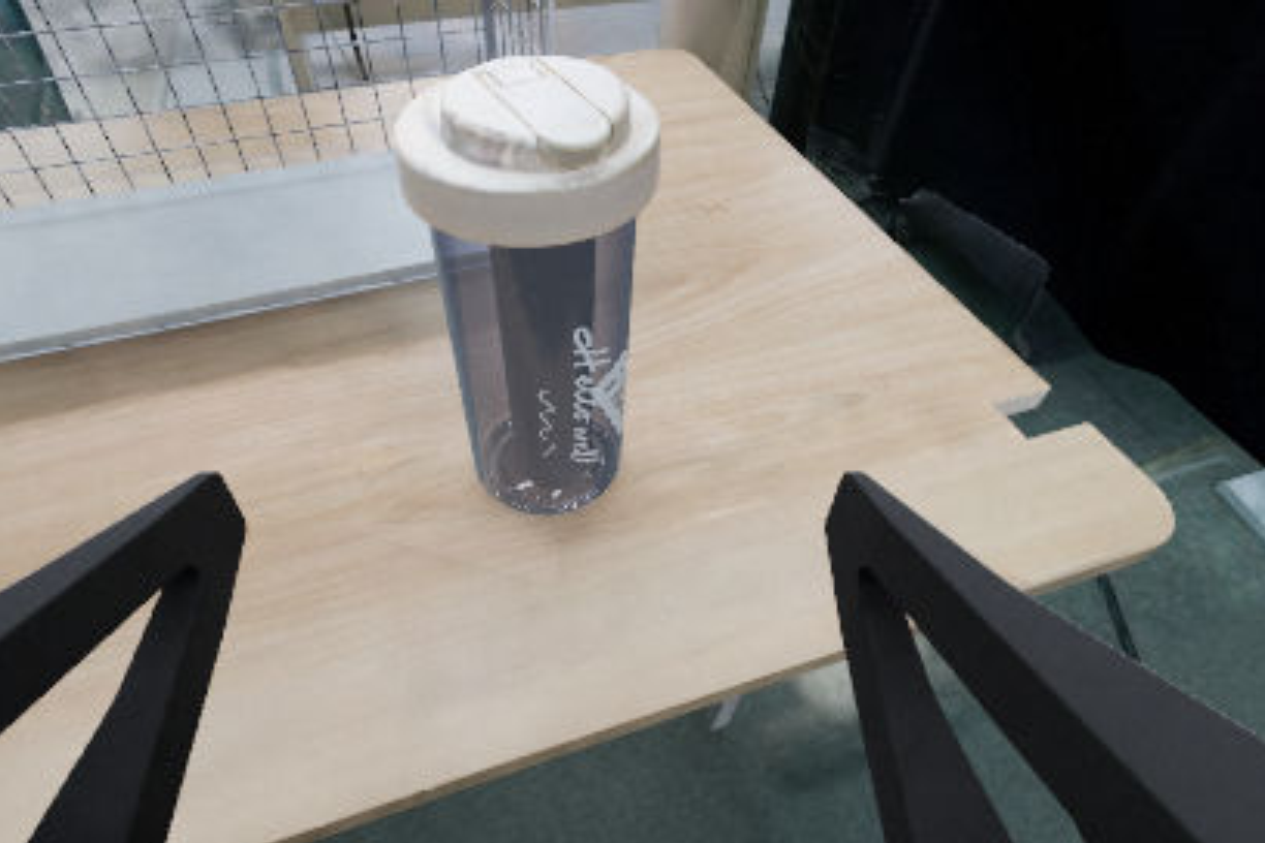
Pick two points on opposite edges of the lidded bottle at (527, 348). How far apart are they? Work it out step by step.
Real size: about 17.8 cm
Edge pixels: (527, 55), (527, 513)
Size in pixels = 513 - 55 = 458 px
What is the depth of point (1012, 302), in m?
1.312
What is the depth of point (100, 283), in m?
0.409
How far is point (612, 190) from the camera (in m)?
0.193
